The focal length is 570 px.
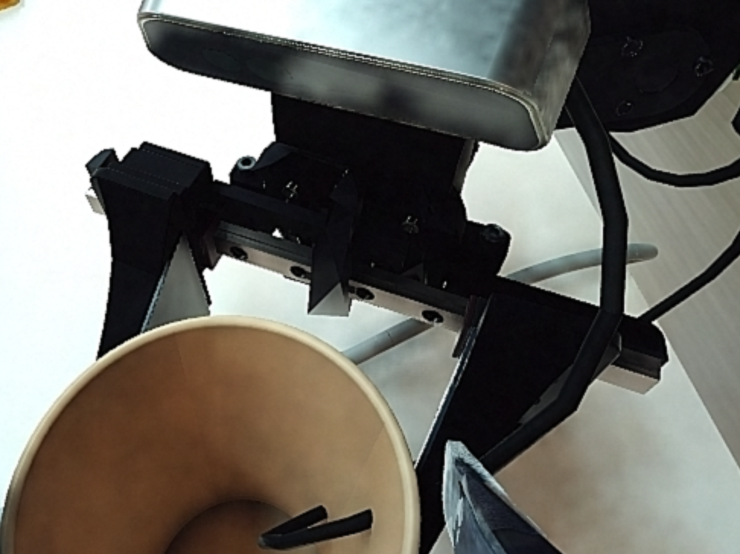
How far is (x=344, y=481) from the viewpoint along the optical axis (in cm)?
14.9

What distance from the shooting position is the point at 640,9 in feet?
0.590

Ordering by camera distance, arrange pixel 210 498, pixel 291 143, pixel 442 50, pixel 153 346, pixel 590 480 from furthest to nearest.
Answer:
pixel 590 480, pixel 210 498, pixel 291 143, pixel 153 346, pixel 442 50

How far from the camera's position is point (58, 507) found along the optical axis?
0.115 meters

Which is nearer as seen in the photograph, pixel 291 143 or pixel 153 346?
pixel 153 346

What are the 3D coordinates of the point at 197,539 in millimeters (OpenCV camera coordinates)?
(-56, 83, 182)

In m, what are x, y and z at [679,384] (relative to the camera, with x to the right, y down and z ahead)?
(0.125, 0.043, 0.262)

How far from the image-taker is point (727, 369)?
1.207 meters

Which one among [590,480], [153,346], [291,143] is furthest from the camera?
[590,480]

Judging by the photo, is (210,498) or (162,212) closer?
(162,212)

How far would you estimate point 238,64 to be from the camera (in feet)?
0.323

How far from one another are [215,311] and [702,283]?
182mm

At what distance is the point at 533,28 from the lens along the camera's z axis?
8.3cm

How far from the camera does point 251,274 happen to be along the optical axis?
0.266 m

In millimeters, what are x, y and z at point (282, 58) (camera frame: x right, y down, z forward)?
(-15, -37, 91)

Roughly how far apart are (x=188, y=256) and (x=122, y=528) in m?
0.074

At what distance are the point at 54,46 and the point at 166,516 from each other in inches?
13.56

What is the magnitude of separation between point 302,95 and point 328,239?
0.170 feet

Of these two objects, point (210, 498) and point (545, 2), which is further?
point (210, 498)

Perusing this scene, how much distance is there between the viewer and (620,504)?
0.744ft

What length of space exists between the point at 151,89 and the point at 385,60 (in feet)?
1.024

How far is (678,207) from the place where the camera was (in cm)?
148.2

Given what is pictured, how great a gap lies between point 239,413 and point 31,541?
6.1 centimetres
